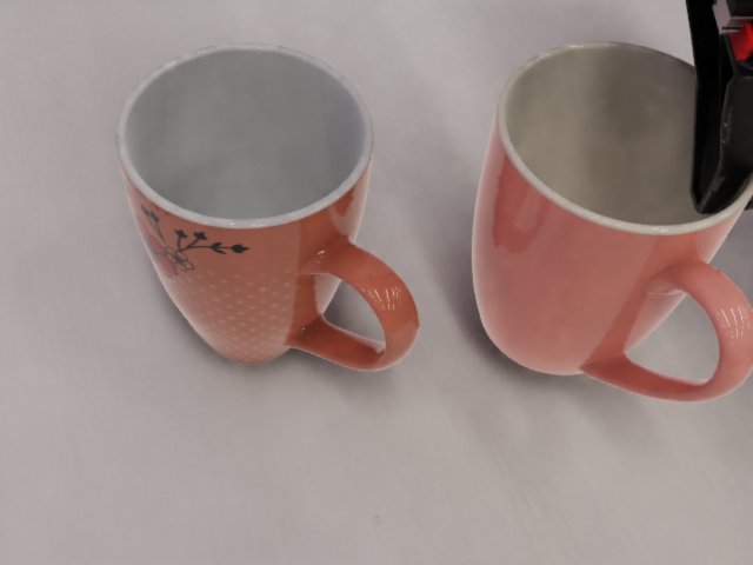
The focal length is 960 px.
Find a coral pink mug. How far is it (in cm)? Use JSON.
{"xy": [568, 238], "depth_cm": 28.3}
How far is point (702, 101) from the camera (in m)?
0.31
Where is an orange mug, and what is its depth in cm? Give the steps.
Location: (217, 208)
Edge pixels: (222, 43), (294, 348)
Apparent span = sqrt((294 - 222)**2 + (348 - 43)**2) = 313 px
Actual span ~ 11.3 cm
Distance = focal length * actual span / apparent span = 960 * 11.3 / 313 = 34.7 cm
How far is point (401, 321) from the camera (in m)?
0.30
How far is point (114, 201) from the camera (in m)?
0.42
